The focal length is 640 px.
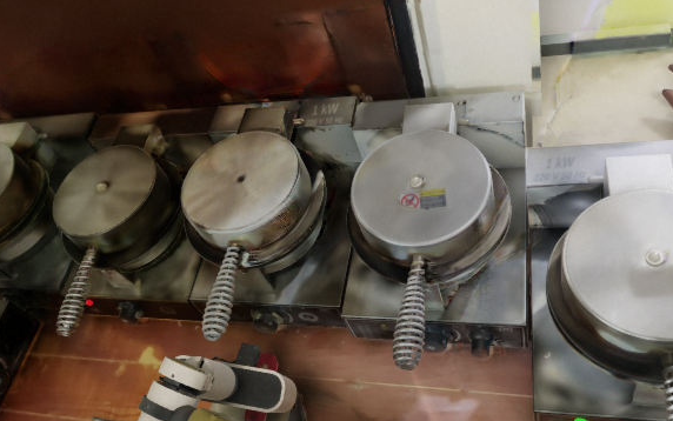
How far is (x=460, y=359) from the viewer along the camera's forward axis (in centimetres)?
92.9

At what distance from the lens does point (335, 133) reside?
0.998 meters

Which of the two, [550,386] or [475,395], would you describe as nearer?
[550,386]

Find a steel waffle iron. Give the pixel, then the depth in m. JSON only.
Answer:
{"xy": [473, 280], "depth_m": 0.881}

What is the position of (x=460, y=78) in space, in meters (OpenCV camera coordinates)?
(0.191, -0.204, 0.979)

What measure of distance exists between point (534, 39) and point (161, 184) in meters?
0.594

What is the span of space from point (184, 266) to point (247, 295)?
138 millimetres

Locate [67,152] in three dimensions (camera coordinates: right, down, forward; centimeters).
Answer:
(-51.1, -11.0, 118.8)

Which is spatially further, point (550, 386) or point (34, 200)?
point (34, 200)

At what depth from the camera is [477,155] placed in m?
0.793

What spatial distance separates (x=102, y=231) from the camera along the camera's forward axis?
932mm

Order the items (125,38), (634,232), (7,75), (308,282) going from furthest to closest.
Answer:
(7,75)
(125,38)
(308,282)
(634,232)

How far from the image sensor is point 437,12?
883 mm

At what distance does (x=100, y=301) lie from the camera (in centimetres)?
106.7

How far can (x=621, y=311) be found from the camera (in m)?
0.641

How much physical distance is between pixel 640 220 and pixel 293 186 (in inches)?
16.33

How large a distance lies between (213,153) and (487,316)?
1.464 ft

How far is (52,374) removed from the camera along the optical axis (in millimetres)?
1105
